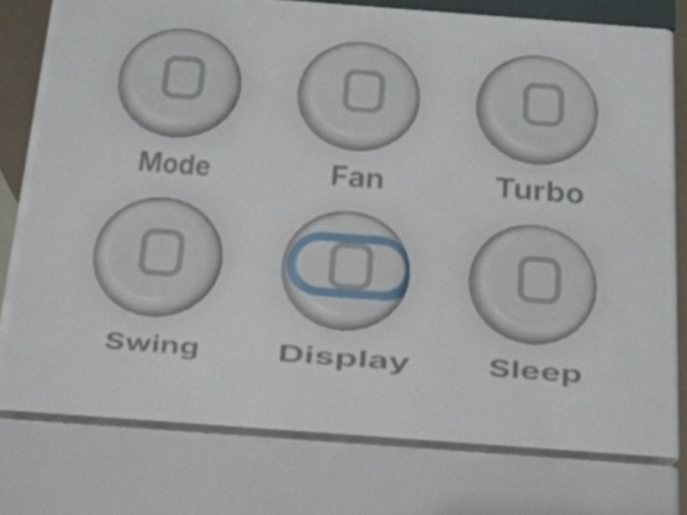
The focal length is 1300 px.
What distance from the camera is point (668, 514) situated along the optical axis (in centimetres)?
9.8

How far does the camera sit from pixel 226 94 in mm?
111

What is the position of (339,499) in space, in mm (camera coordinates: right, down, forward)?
(0, 18, 98)

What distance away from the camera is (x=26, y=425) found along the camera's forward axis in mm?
100

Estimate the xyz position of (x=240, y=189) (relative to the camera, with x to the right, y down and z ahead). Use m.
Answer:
(-0.008, -0.006, 0.108)

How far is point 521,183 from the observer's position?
10.9cm

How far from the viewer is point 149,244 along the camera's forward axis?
0.105 metres

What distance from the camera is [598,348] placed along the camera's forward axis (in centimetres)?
10.3

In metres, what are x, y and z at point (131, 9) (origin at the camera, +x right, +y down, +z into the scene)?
(-0.018, -0.021, 0.115)

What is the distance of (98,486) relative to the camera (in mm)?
98

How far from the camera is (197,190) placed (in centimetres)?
10.8

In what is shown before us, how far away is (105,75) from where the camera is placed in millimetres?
112
